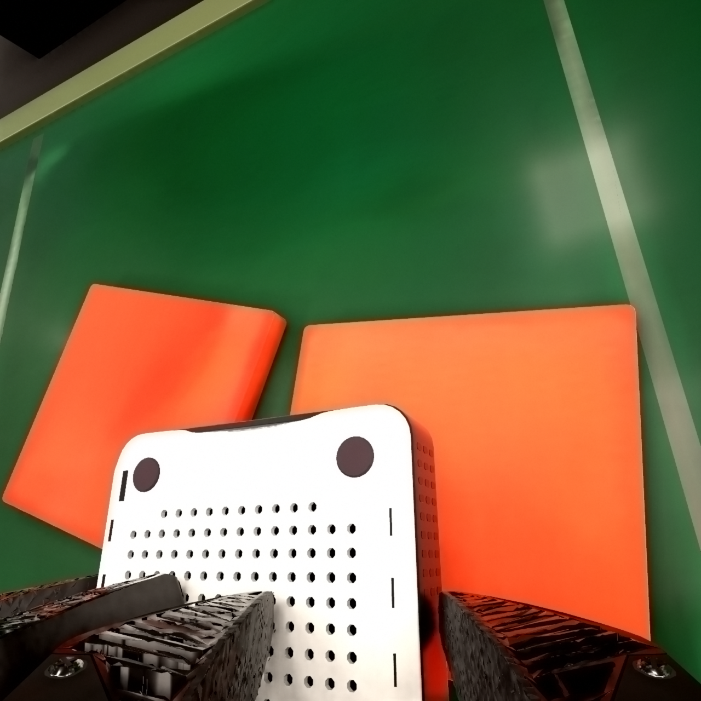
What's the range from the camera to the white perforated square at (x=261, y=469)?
The picture puts the white perforated square at (x=261, y=469) at a depth of 14.9 cm.
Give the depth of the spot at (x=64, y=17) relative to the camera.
In this image, the depth of the spot at (x=64, y=17) is roughly 45.3 cm.
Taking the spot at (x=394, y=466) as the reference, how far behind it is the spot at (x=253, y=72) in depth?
The distance from the camera to the spot at (x=253, y=72) exceeds that to the spot at (x=394, y=466) by 21.3 cm.
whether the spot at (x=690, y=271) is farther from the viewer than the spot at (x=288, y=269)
No
